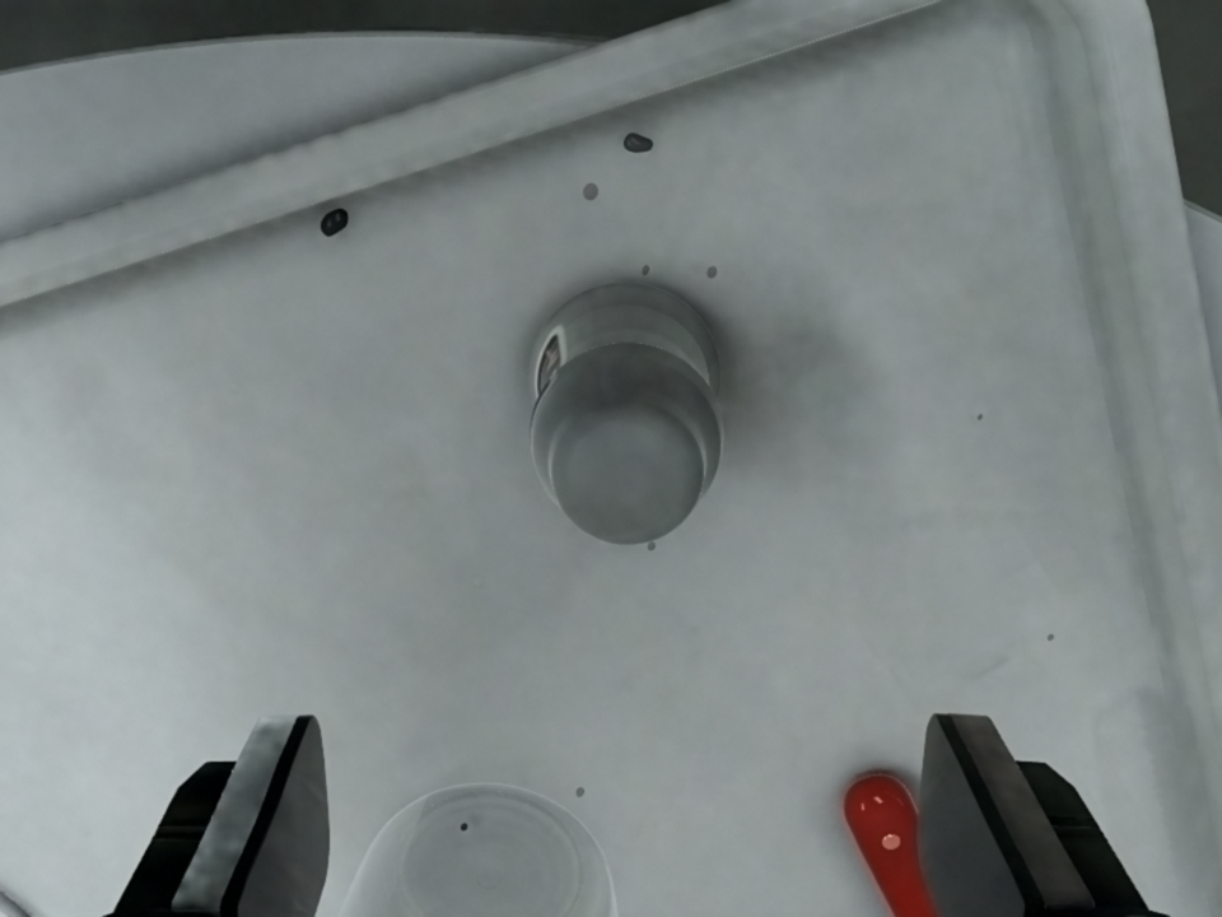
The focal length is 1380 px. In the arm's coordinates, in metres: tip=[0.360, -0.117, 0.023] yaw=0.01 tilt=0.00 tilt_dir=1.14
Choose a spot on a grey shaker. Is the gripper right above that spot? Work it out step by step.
Grey shaker: pixel (592, 386)
Spot straight below the gripper: (619, 499)
Offset right in the picture ≈ -0.006 m
Offset up in the picture ≈ 0.018 m
Picture right, in the arm's axes = (cos(yaw), sin(yaw)) = (cos(0.01), sin(0.01)) = (1.000, 0.010)
Picture up, in the arm's axes = (-sin(yaw), cos(yaw)) = (-0.010, 1.000)
Move = offset right · picture right + offset up · picture up = -0.006 · (1.000, 0.010) + 0.018 · (-0.010, 1.000) = (-0.006, 0.018) m
New position = tip + move = (0.360, -0.117) + (-0.006, 0.018) = (0.354, -0.099) m
Length of the move = √((-0.006)² + 0.018²) = 0.019 m
Lined up (within 0.02 m)? 0.019 < 0.02, so yes
